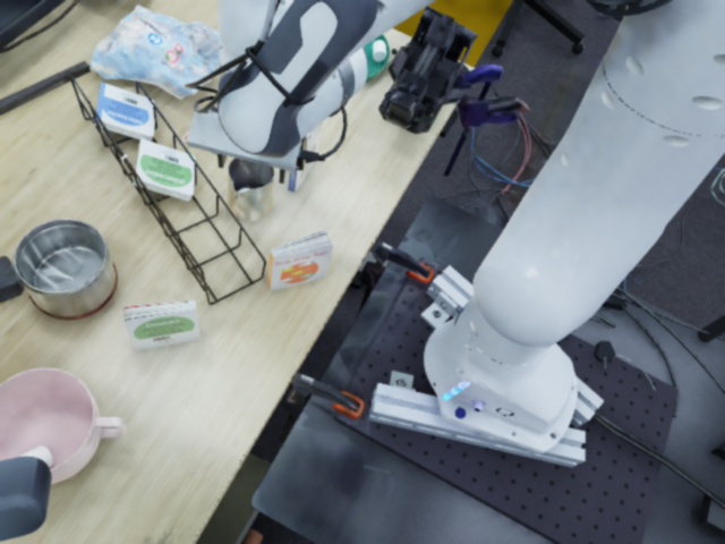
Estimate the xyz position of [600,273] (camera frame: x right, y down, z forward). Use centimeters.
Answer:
(19.7, 0.1, 52.1)

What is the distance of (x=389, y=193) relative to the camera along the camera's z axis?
3.561 feet

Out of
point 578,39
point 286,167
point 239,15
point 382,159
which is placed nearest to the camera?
point 239,15

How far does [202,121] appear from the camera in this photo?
2.473 feet

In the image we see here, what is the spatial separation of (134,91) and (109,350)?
1.582 ft

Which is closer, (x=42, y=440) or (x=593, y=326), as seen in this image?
(x=42, y=440)

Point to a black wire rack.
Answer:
(159,219)

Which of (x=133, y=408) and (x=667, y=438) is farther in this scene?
(x=667, y=438)

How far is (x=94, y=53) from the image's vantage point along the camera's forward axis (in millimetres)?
1055

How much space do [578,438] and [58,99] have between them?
98.2 centimetres

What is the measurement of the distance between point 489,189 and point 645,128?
66.90 inches

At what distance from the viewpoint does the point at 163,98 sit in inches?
43.41

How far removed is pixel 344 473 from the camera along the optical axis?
86.7 cm

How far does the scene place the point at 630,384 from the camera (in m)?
0.981

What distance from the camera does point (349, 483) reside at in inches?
33.93

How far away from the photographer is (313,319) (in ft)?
3.104

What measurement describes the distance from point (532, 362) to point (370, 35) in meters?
0.434

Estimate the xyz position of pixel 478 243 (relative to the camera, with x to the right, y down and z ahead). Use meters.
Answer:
(0.199, -0.050, 1.087)

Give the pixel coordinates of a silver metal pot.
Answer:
(65, 274)
